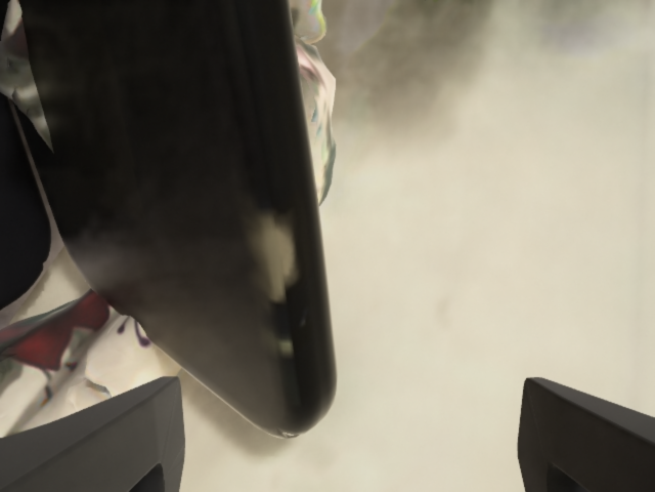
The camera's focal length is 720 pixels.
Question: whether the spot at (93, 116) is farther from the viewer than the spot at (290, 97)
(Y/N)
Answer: Y

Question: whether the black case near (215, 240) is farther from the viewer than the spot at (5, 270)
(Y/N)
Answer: N

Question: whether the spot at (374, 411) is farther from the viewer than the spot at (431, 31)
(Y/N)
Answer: N

